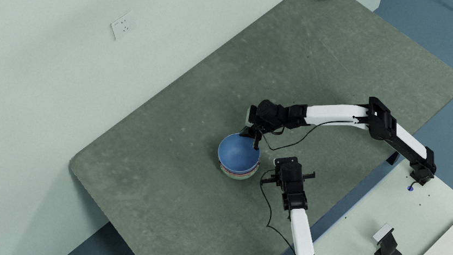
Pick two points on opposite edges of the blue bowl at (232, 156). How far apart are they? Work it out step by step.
True size ≈ 14.5 cm
Edges: (218, 146), (257, 161)
Size in pixels = √((257 − 218)² + (161 − 146)²) = 42 px
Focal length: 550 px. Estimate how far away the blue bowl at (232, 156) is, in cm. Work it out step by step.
Distance from the camera = focal length × true size ÷ size in pixels = 550 × 14.5 ÷ 42 = 189.9 cm
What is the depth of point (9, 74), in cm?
160.3
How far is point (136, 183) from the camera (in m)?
2.023
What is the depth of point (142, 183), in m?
2.021
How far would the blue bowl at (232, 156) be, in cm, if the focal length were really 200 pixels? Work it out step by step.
Distance from the camera = focal length × true size ÷ size in pixels = 200 × 14.5 ÷ 42 = 69.0 cm
